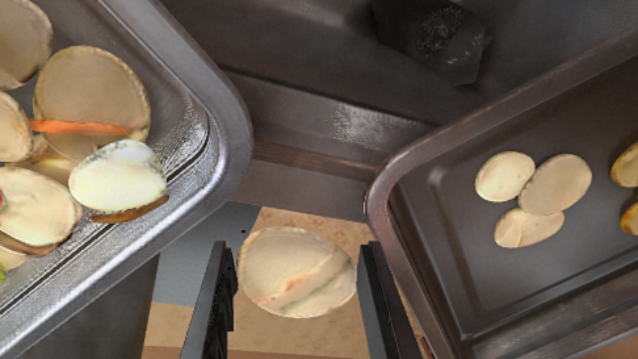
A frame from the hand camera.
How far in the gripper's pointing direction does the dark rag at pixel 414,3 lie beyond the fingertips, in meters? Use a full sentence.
In the gripper's forward direction, the gap from the tips to the dark rag at pixel 414,3 measures 0.334 meters.
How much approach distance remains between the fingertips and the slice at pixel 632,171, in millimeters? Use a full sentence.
The approach depth from the fingertips to the slice at pixel 632,171 is about 102 millimeters.
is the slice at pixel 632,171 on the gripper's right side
Yep
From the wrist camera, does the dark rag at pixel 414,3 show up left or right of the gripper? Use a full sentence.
For alignment with the dark rag at pixel 414,3, the direction of travel is right.
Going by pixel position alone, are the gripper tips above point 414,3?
Nope.
